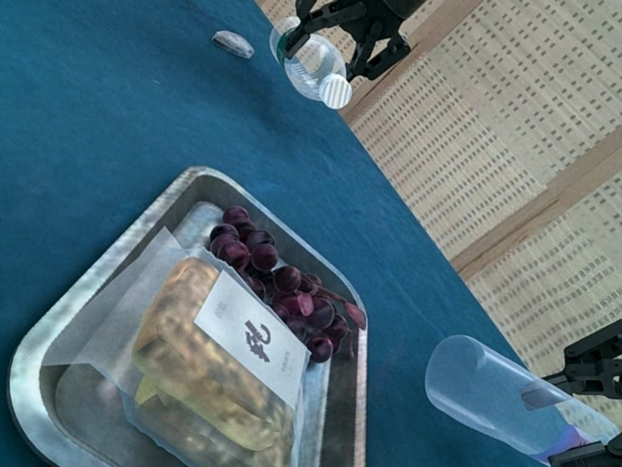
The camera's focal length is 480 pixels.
10 centimetres: is the spot at pixel (369, 439) farther than that from the camera? Answer yes or no.
=> Yes.
100 centimetres: is the clear correction tape at (243, 50) farther than that from the camera? Answer yes or no.
=> No.
200 centimetres: is the spot at pixel (348, 131) farther than that from the camera? Answer yes or no.
=> No.
50 centimetres: is the spot at pixel (48, 152) farther than that from the camera? Answer yes or no.
=> No.
50 centimetres: is the spot at pixel (65, 113) farther than that from the camera? Answer yes or no.
=> No.
20 centimetres: is the spot at pixel (417, 366) farther than that from the camera? Answer yes or no.
=> Yes.
How much is the distance from the food package at (171, 367) to the clear correction tape at (243, 50)? A rough figure will do. Say it as you would aloud.
=> Fifty-eight centimetres.
How far off is the food package at (171, 367) from whoever took this picture? A rough figure will do. Say it as you would aloud.
=> Nineteen centimetres.
